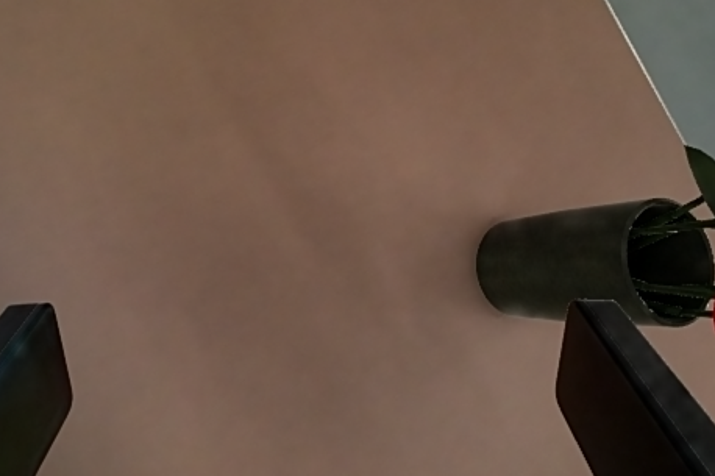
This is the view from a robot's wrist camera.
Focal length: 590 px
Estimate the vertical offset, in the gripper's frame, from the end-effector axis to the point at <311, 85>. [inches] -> 2.7 inches down
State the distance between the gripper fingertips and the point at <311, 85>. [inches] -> ~16.7 inches
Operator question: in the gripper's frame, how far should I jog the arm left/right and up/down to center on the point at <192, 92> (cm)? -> 10.6 centimeters to the left, 6.3 centimeters down
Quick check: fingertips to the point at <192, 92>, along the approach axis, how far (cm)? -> ~37.7 centimeters
